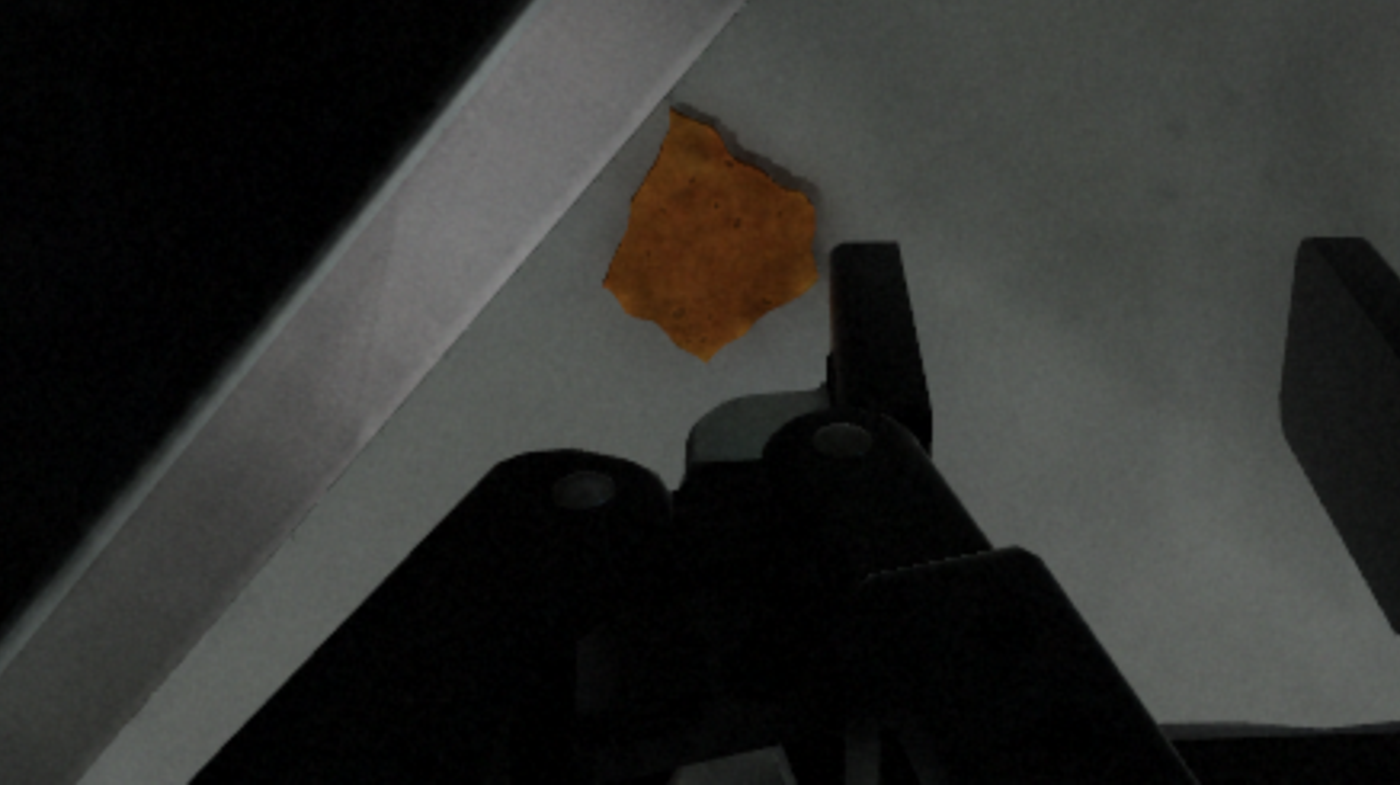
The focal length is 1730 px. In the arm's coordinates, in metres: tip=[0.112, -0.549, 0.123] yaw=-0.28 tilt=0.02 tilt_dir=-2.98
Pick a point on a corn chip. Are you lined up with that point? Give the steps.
Corn chip: at (696, 209)
Spot straight below the gripper: (1054, 228)
Offset right in the picture ≈ -0.041 m
Offset up in the picture ≈ 0.004 m
Picture right, in the arm's axes = (cos(yaw), sin(yaw)) = (cos(-0.28), sin(-0.28)) = (0.961, -0.276)
Picture up, in the arm's axes = (-sin(yaw), cos(yaw)) = (0.276, 0.961)
Move = offset right × picture right + offset up × picture up = -0.041 × (0.961, -0.276) + 0.004 × (0.276, 0.961) = (-0.038, 0.015) m
New position = tip + move = (0.112, -0.549) + (-0.038, 0.015) = (0.074, -0.534) m
Distance to move = √((-0.038)² + 0.015²) = 0.041 m
Lined up (within 0.02 m)? 0.041 ≥ 0.02, so no
